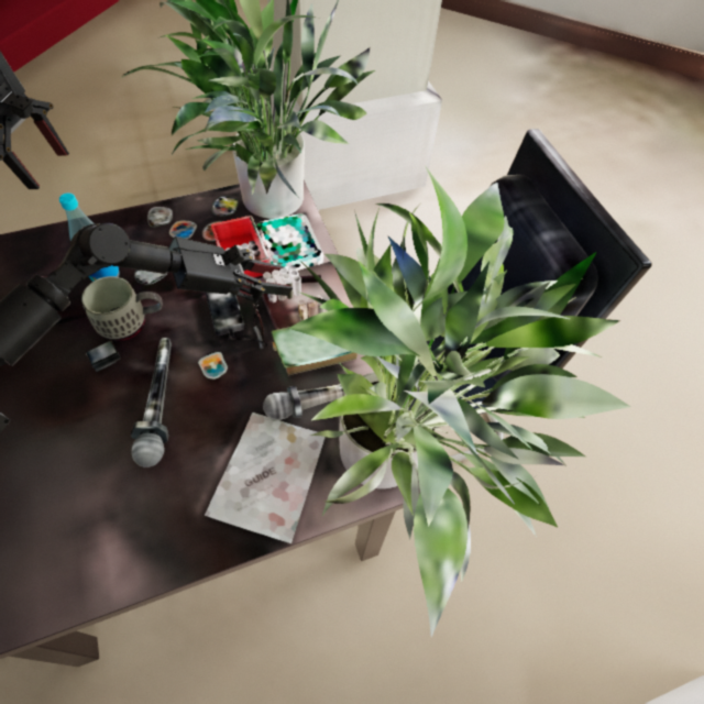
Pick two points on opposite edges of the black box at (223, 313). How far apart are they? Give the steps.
Physical span ≈ 6.2 cm
Edges: (211, 317), (240, 309)
Span in pixels = √((240 − 211)² + (317 − 309)²) = 30 px
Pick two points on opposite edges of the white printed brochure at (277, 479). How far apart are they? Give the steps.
Physical span ≈ 15.2 cm
Edges: (228, 463), (308, 489)
Span in pixels = √((308 − 228)² + (489 − 463)²) = 84 px
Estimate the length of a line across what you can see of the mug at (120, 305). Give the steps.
Physical span ≈ 12.4 cm
Edges: (95, 279), (140, 326)
Span in pixels = √((140 − 95)² + (326 − 279)²) = 65 px
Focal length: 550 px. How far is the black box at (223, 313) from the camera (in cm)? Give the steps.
Distance from the camera = focal length × physical span ÷ span in pixels = 550 × 6.2 ÷ 30 = 113.7 cm
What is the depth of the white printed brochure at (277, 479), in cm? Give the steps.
Distance from the camera = focal length × physical span ÷ span in pixels = 550 × 15.2 ÷ 84 = 99.5 cm
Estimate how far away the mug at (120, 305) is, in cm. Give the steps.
Distance from the camera = focal length × physical span ÷ span in pixels = 550 × 12.4 ÷ 65 = 104.9 cm
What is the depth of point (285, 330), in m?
1.110
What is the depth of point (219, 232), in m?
1.266
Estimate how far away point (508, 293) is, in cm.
76.0
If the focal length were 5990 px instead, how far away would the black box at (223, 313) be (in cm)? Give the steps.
Distance from the camera = focal length × physical span ÷ span in pixels = 5990 × 6.2 ÷ 30 = 1237.9 cm
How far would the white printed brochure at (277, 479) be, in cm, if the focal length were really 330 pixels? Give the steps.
Distance from the camera = focal length × physical span ÷ span in pixels = 330 × 15.2 ÷ 84 = 59.7 cm
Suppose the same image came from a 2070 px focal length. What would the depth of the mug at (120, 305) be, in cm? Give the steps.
Distance from the camera = focal length × physical span ÷ span in pixels = 2070 × 12.4 ÷ 65 = 394.9 cm
